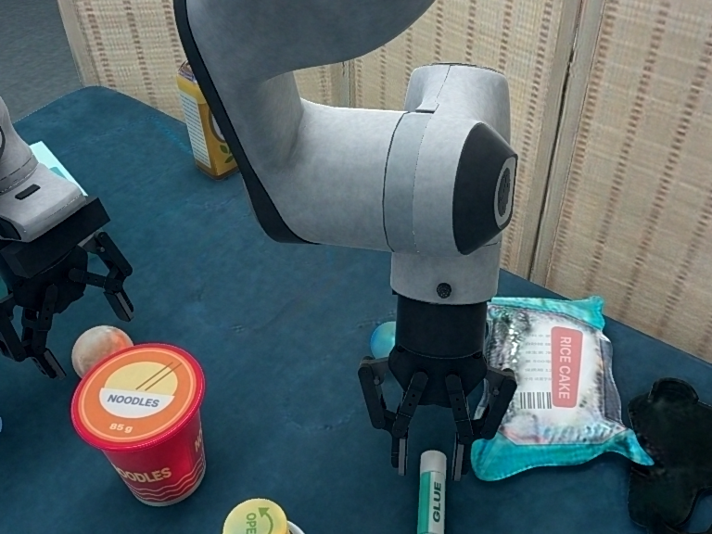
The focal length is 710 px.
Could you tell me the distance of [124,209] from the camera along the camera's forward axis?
3.242 ft

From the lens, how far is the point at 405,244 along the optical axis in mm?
459

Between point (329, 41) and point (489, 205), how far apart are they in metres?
0.20

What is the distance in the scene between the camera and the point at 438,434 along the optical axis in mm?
703

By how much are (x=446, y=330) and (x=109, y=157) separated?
2.386 ft

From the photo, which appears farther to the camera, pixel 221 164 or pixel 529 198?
pixel 529 198

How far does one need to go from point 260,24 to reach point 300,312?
1.887ft

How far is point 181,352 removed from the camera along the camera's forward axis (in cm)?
62.6

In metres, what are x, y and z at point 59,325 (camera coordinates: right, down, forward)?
(-0.348, 0.069, 0.830)

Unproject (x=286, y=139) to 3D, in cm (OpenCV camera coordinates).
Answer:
(-4.3, -7.8, 43.4)

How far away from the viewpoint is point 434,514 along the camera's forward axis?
2.023ft

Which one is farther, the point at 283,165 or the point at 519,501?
the point at 519,501

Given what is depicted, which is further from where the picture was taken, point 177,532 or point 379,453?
point 379,453

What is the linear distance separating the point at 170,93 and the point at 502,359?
0.91 metres

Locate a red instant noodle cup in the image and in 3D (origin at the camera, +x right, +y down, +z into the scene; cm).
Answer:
(140, 399), at (-18.0, 11.0, 59.0)

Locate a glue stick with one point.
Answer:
(428, 492)

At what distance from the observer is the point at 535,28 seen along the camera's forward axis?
3.213 feet

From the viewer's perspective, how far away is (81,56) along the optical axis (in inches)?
50.16

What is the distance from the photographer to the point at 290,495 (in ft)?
2.17
